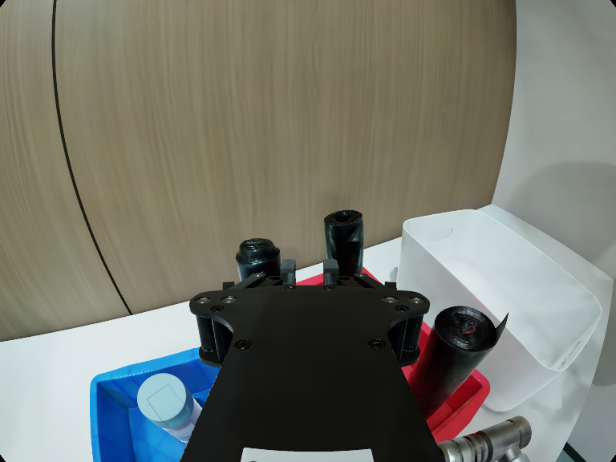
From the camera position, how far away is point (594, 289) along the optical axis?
345 mm

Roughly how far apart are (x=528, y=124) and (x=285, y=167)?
2.456 ft

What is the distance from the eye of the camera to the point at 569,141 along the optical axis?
0.436m

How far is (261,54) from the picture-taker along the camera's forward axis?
27.3 cm

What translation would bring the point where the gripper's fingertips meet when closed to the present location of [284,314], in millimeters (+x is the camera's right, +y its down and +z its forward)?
(-9, 1, -76)

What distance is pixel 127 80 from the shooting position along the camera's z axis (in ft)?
0.706

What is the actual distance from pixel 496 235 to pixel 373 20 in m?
0.410

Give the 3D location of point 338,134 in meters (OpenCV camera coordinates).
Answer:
(0.047, -0.146, 0.377)

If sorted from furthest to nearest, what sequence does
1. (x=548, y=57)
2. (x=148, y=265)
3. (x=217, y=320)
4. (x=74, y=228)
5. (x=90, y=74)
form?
(x=548, y=57) > (x=148, y=265) > (x=74, y=228) > (x=90, y=74) > (x=217, y=320)

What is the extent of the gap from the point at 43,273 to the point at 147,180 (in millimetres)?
236

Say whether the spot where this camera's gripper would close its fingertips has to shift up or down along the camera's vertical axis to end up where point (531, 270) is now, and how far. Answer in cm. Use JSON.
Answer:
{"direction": "down", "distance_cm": 3.7}

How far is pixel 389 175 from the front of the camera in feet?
1.519

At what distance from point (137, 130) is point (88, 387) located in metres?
0.347

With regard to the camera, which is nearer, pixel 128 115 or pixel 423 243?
pixel 128 115

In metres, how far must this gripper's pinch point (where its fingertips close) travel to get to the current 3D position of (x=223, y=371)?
0.108

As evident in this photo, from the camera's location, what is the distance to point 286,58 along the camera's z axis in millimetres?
289

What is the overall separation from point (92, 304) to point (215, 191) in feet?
0.917

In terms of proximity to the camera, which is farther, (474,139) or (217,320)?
(474,139)

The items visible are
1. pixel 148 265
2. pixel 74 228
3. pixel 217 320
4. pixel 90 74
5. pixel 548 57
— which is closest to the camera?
pixel 217 320

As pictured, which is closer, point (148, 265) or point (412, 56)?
point (148, 265)

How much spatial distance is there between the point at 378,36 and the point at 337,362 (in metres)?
0.437

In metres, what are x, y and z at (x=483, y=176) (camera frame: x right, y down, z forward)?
(0.515, -0.159, 0.640)

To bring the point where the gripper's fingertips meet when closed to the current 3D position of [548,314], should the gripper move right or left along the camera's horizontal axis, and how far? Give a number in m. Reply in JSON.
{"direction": "right", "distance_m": 0.373}

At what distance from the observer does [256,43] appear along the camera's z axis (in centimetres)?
26.3

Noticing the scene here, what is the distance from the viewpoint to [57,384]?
0.673 ft

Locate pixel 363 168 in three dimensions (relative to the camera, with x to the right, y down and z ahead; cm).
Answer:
(9.4, -10.5, 42.9)

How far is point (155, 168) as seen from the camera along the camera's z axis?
11.07 inches
